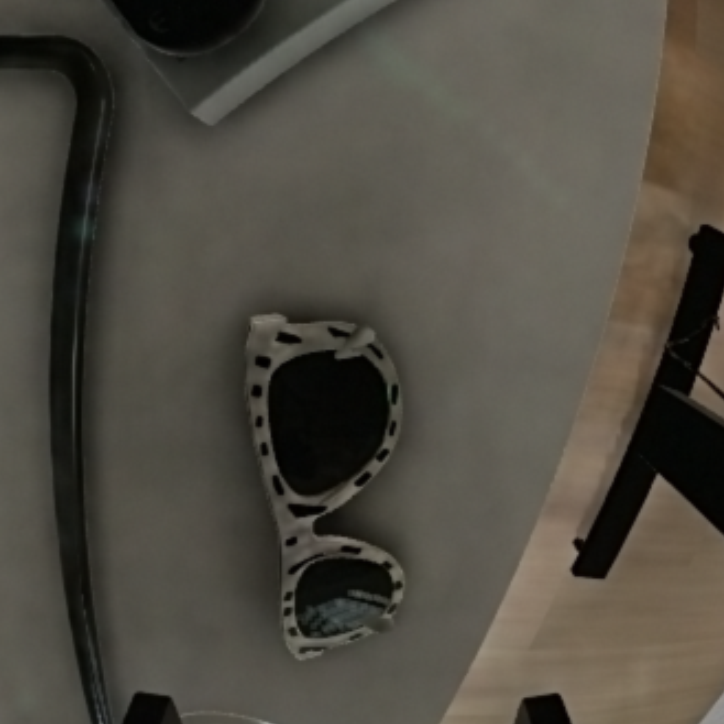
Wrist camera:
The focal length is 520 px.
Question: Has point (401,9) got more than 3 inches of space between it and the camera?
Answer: Yes.

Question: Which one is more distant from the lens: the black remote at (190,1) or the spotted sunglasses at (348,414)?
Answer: The spotted sunglasses is further away.

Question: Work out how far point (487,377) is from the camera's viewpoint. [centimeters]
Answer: 15.2 centimeters from the camera.

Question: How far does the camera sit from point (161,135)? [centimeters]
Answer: I'd estimate 13.2 centimeters.

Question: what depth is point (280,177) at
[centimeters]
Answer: Somewhere near 13.7 centimeters.

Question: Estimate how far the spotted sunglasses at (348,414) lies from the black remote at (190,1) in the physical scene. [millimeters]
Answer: Around 112 millimeters.

